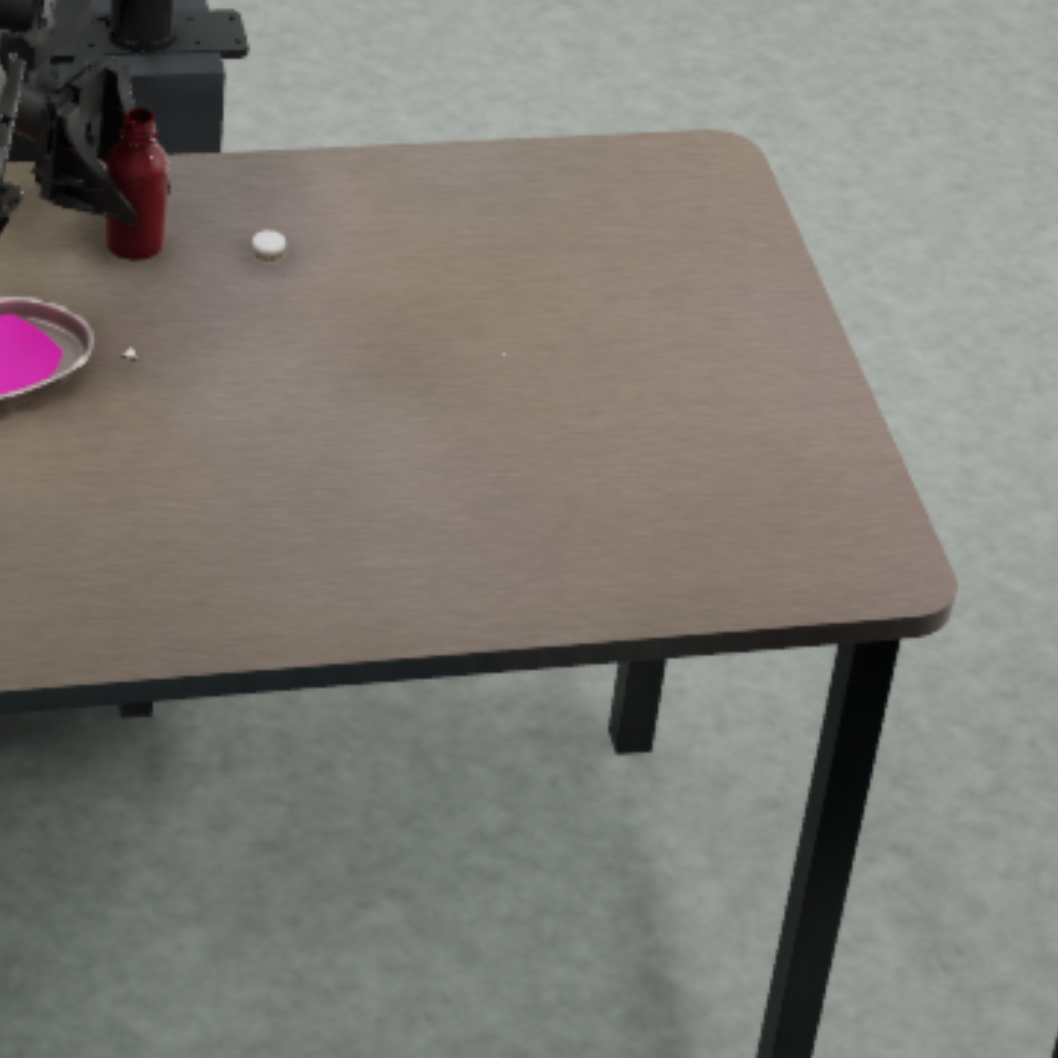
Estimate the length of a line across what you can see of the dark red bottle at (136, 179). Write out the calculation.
Real span ≈ 14.0 cm
Opposite edges: (136, 109), (136, 261)
Span in pixels = 261 − 109 = 152 px
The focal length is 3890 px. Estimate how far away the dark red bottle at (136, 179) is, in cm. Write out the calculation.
Depth = focal length × real span / span in pixels = 3890 × 14.0 / 152 = 358.3 cm
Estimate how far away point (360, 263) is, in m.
3.497
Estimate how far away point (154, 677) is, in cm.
305.6
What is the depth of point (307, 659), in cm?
309.2
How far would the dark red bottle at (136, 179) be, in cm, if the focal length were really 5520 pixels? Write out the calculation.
Depth = focal length × real span / span in pixels = 5520 × 14.0 / 152 = 508.4 cm
